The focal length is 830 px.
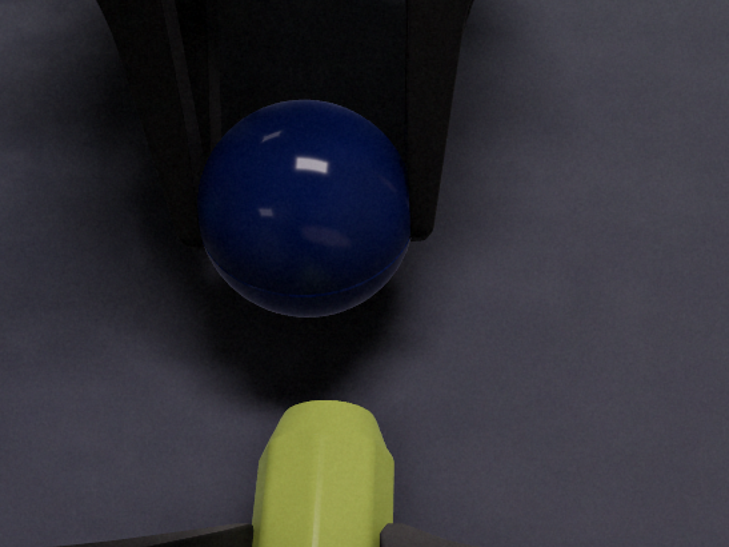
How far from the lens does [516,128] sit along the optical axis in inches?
7.24

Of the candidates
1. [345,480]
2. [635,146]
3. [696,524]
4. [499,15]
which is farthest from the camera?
[499,15]

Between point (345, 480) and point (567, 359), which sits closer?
point (345, 480)

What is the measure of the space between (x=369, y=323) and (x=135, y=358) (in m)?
0.044

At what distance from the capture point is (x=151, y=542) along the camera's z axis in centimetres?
7.8

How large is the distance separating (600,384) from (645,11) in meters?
0.108

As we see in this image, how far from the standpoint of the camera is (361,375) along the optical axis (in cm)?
15.1

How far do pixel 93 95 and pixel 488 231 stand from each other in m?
0.098

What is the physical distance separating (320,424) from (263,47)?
0.393ft

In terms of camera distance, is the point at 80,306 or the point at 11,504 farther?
the point at 80,306

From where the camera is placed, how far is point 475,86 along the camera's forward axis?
0.631ft

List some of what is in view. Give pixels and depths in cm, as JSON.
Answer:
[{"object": "dark blue ball", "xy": [325, 222], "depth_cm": 11.7}]

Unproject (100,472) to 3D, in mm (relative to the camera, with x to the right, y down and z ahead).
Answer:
(-45, 34, 143)

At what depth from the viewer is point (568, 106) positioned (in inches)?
7.37

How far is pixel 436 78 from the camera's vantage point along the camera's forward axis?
0.395ft

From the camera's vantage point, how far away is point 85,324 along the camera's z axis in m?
0.160

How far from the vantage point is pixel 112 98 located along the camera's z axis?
0.196 metres

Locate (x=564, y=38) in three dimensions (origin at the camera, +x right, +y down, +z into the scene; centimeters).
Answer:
(4.9, -5.7, 20.1)
